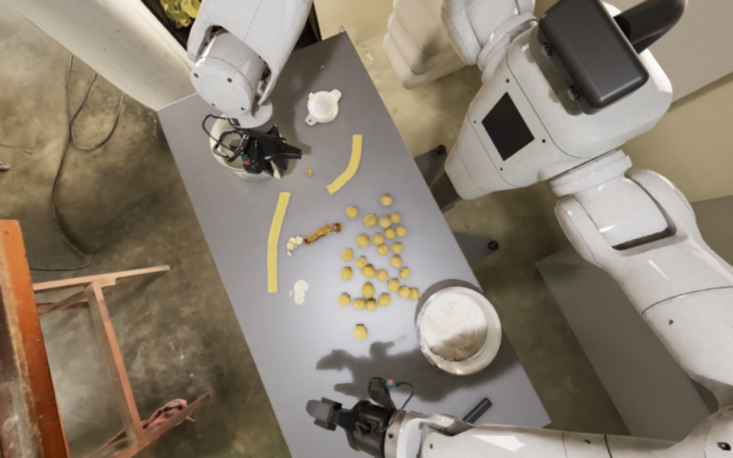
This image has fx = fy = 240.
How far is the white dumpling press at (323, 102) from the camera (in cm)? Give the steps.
Actual size ≈ 9.4 cm
Edges: (321, 122), (325, 91)
Size in the image = √((325 − 321)² + (122 − 91)²) = 31 px
Distance = focal length × actual size ÷ size in the image = 240 × 9.4 ÷ 31 = 72.8 cm
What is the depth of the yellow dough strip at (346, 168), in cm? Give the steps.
Actual size ≈ 18.6 cm
Edges: (334, 192), (362, 138)
Size in the image = √((362 − 334)² + (192 − 138)²) = 61 px
Distance = focal length × actual size ÷ size in the image = 240 × 18.6 ÷ 61 = 73.2 cm
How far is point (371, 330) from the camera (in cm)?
64.3
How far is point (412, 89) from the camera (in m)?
1.758
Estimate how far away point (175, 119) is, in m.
0.723
